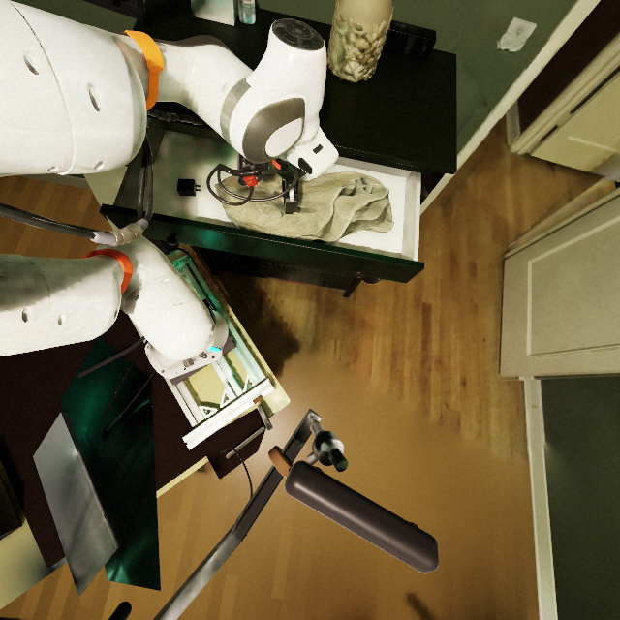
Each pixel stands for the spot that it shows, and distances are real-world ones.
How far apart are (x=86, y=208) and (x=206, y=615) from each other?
228.1 cm

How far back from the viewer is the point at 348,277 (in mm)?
1514

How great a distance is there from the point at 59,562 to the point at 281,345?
115.7cm

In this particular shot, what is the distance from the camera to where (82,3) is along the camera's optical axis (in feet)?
2.889

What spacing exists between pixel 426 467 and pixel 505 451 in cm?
49.2

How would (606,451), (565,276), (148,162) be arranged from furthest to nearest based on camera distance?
(565,276)
(606,451)
(148,162)

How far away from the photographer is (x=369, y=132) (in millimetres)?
731

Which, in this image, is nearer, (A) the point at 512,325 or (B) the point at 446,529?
(B) the point at 446,529

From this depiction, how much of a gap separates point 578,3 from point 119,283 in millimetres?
1242

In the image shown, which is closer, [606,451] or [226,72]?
[226,72]

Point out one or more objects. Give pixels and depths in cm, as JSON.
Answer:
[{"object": "black rectangular box", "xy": [420, 39], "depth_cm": 77.3}]

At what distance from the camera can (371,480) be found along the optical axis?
1.547 m

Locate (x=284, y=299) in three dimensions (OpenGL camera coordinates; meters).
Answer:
(-0.158, 0.063, -1.760)

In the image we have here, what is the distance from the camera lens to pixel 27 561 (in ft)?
2.257

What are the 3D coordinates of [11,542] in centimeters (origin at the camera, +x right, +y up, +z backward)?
(-72.6, -56.3, -69.4)

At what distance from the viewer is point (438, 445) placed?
1633 millimetres

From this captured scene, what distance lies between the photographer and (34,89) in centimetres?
18.8

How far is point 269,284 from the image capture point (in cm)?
177.6
